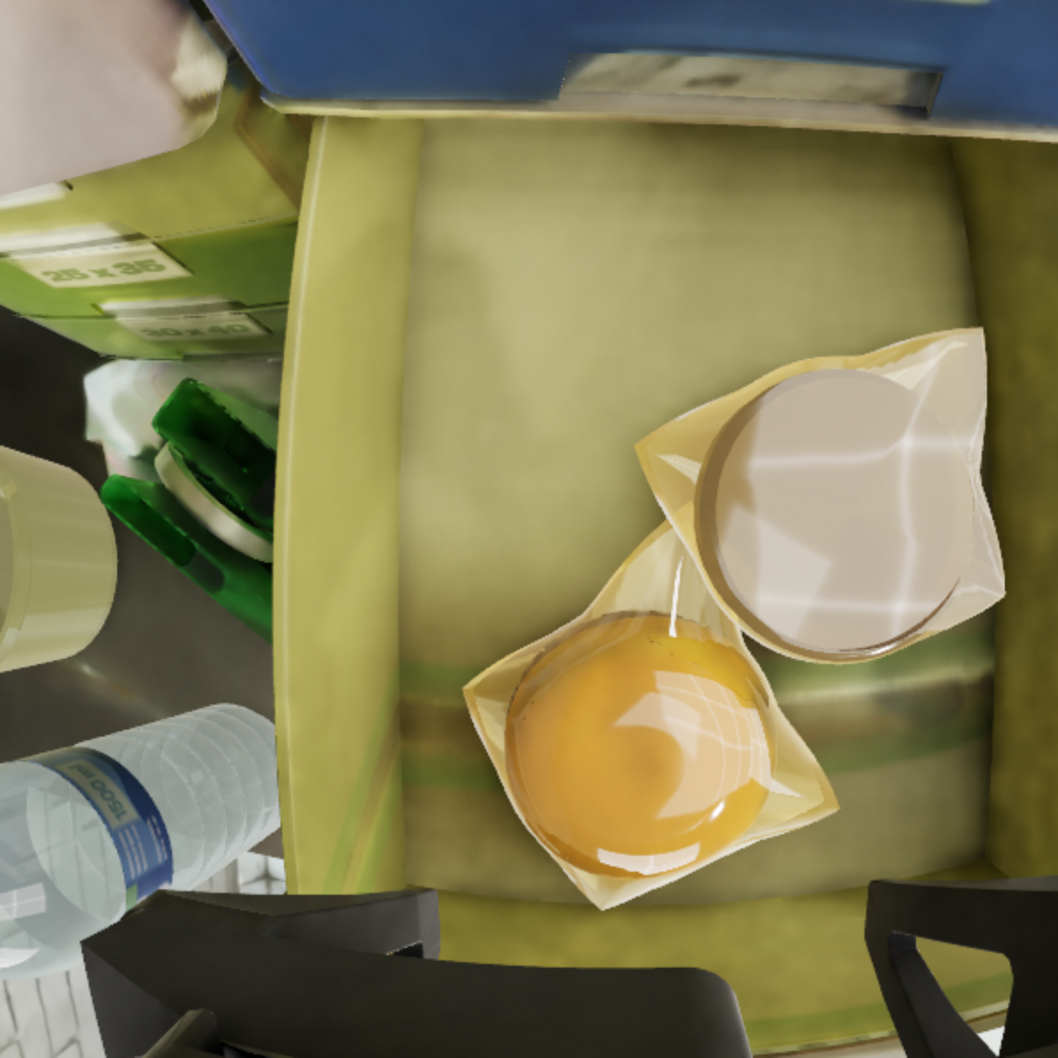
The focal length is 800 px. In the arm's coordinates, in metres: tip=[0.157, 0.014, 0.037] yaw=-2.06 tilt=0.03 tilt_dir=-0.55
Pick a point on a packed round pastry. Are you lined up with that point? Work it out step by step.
Packed round pastry: pixel (600, 750)
Where the gripper would land: (643, 822)
Error right in the picture ≈ -0.012 m
Error up in the picture ≈ 0.022 m
Picture right, in the arm's axes = (cos(yaw), sin(yaw)) = (cos(-2.06), sin(-2.06)) = (-0.470, -0.883)
Picture up, in the arm's axes = (-sin(yaw), cos(yaw)) = (0.883, -0.470)
Move = error right · picture right + error up · picture up = -0.012 · (-0.470, -0.883) + 0.022 · (0.883, -0.470) = (0.025, 0.000) m
Target = tip + move = (0.157, 0.014) + (0.025, 0.000) = (0.182, 0.014) m
Distance to move = √(0.025² + 0.000²) = 0.025 m
Lined up (within 0.02 m)? 0.025 ≥ 0.02, so no
